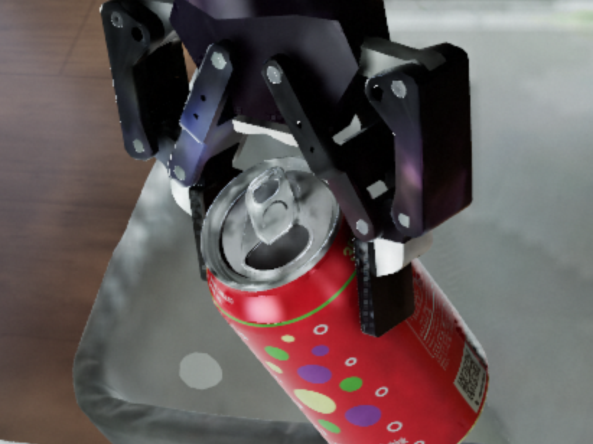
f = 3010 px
What is the distance between the camera and pixel (409, 188) in feet? Answer in JSON.
=> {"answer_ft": 3.2}
What is the distance between the camera and pixel (577, 408) in feet? Answer in JSON.
=> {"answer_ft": 5.8}
What is the distance between the camera and pixel (452, 407) in feet? Answer in JSON.
=> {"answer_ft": 3.5}
What is the distance between the camera and pixel (456, 372) in feet? Answer in JSON.
=> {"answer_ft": 3.5}
What is the distance between the camera and pixel (178, 330) in feet? Answer in JSON.
=> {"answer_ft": 5.2}
